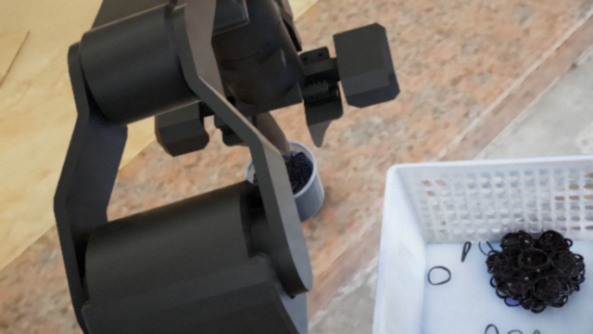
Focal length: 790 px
Depth-wise, of the white basket near [398, 288] and the clear cup near [309, 207], the nearer is the white basket.
The range from the camera to the point at [580, 304] is 619 mm.
The depth of the point at [128, 66] is 294 mm.
The point at [407, 200] lies at roughly 640 mm from the camera.
The point at [162, 100] has a depth from the camera of 302 mm.
The point at [501, 277] has a depth from the camera of 622 mm.
The point at [261, 166] appears at a camera distance of 279 mm.
